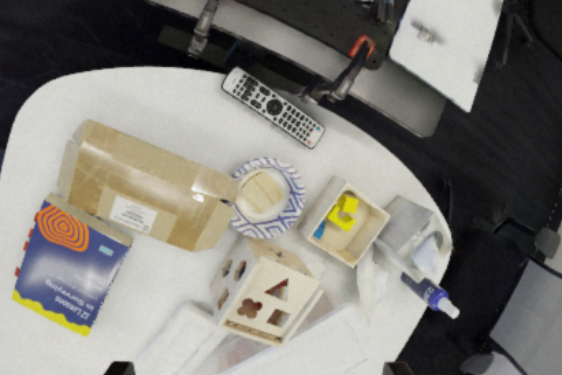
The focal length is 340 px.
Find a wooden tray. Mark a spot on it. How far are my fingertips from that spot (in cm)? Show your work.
Where the fingertips would meet: at (258, 367), depth ≈ 11.7 cm
Wooden tray: at (360, 234), depth ≈ 69.2 cm
Ahead = object depth - fingertip depth = 69.2 - 11.7 = 57.5 cm
Right of the fingertips ≈ 21.5 cm
Down from the fingertips ≈ -1.0 cm
Straight-line distance = √(ahead² + right² + down²) = √(57.5² + 21.5² + (-1.0)²) = 61.4 cm
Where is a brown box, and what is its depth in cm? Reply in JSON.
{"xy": [156, 179], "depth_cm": 51.2}
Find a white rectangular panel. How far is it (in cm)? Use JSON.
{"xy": [445, 7], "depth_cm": 43.6}
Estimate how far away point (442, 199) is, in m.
1.67
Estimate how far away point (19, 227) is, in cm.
54.7
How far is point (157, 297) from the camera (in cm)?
65.7
